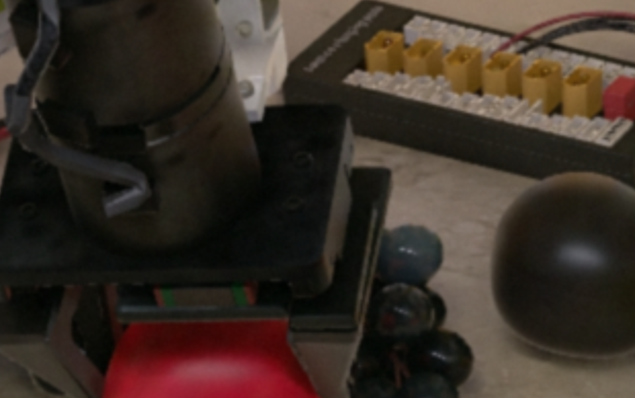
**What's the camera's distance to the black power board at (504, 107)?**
1.73 m, roughly.

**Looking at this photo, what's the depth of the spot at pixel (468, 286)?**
That's 1.66 m.

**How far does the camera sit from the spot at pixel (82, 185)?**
Roughly 1.44 m from the viewpoint.

